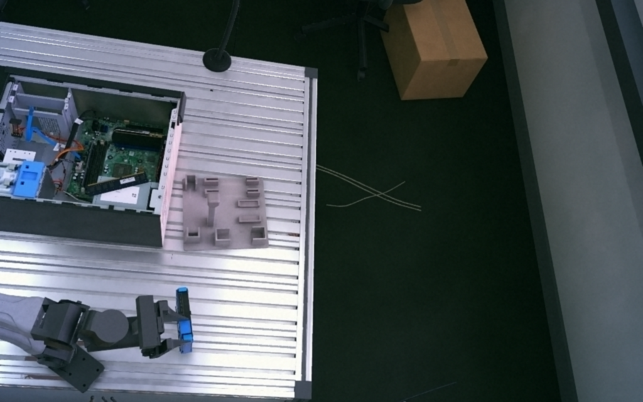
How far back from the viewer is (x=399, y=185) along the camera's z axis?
2654 mm

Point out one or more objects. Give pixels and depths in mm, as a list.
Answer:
- memory module [132,182]: 1348 mm
- parts holder tray [222,203]: 1546 mm

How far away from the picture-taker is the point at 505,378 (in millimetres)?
2328

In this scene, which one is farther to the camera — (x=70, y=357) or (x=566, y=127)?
(x=566, y=127)

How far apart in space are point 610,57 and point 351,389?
1.62 meters

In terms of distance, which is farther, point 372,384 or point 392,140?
point 392,140

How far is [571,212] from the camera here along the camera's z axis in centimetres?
241.0

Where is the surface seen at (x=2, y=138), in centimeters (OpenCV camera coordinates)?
(-76.2, -14.9, 139.0)

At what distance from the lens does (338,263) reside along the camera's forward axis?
2421 millimetres

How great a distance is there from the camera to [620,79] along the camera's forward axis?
2.03 meters

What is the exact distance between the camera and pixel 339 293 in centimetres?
236.1

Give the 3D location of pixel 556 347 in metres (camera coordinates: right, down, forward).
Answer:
(0.968, 0.603, 2.402)

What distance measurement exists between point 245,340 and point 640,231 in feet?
4.70

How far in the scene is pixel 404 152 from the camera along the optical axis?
9.001ft

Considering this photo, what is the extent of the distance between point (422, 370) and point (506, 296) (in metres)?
0.52

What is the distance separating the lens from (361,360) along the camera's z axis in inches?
88.66

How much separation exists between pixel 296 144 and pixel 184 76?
39.3cm

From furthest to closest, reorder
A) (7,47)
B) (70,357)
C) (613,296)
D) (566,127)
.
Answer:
(566,127)
(613,296)
(7,47)
(70,357)
